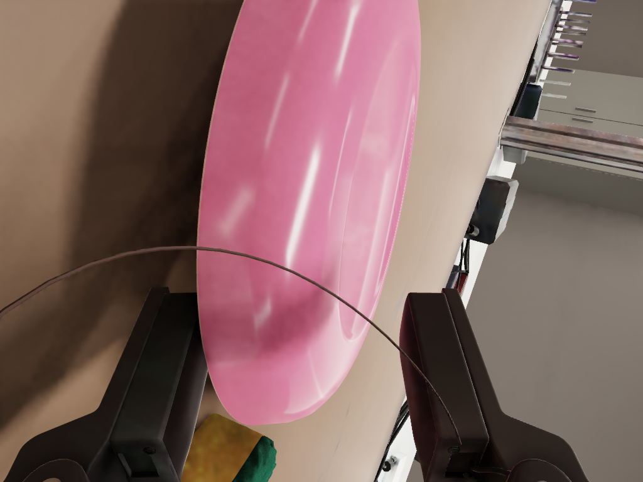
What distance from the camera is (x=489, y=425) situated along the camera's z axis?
98mm

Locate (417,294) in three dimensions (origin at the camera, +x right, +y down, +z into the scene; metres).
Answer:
(0.027, 0.015, 0.130)

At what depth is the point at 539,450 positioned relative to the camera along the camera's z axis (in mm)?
94

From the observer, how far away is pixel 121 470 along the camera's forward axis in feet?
0.34

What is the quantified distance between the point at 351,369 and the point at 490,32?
1.299ft

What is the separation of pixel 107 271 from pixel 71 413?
0.136ft

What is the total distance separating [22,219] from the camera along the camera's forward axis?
10.2 centimetres

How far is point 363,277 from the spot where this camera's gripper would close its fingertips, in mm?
51

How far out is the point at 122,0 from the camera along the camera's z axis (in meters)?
0.11

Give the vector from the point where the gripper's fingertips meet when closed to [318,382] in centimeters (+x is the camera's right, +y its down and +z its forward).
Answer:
(0.3, 2.9, 1.2)

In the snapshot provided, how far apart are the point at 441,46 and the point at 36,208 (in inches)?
12.94

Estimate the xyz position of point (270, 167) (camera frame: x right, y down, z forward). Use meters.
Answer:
(-0.012, -0.017, 0.107)

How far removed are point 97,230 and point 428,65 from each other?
288mm

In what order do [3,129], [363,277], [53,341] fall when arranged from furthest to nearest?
[363,277]
[53,341]
[3,129]

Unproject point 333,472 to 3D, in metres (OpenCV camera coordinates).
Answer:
(0.011, 0.217, 0.439)

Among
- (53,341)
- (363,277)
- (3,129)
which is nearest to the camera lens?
(3,129)

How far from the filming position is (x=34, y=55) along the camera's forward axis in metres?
0.09

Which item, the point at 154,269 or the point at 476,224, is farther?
the point at 476,224

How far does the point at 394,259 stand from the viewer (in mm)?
416

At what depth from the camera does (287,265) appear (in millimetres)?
116

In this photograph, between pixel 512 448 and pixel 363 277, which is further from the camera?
pixel 363 277

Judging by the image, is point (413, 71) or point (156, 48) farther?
point (413, 71)

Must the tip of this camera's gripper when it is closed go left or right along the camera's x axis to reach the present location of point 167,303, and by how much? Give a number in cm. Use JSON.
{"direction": "left", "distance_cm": 3.7}

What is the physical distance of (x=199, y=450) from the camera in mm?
186

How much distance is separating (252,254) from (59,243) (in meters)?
0.05

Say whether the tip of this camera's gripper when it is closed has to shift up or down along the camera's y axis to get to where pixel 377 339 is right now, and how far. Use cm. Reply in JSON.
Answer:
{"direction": "down", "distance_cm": 7.6}

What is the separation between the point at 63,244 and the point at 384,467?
78.3cm
